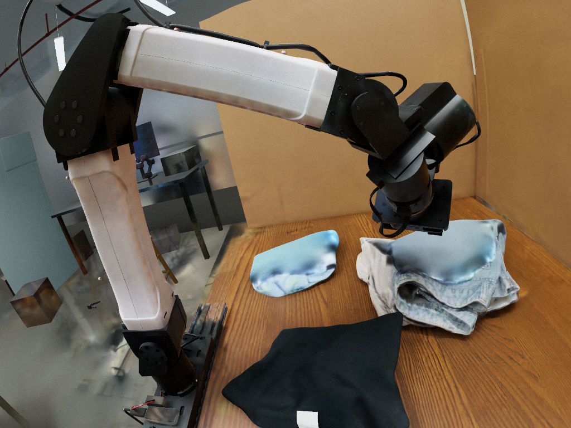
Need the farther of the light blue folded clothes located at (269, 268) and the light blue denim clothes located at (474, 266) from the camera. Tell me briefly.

The light blue folded clothes is further.

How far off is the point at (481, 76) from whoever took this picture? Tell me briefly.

Roughly 58 cm.

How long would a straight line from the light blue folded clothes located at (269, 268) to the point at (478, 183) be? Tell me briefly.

Best guess: 68 cm.

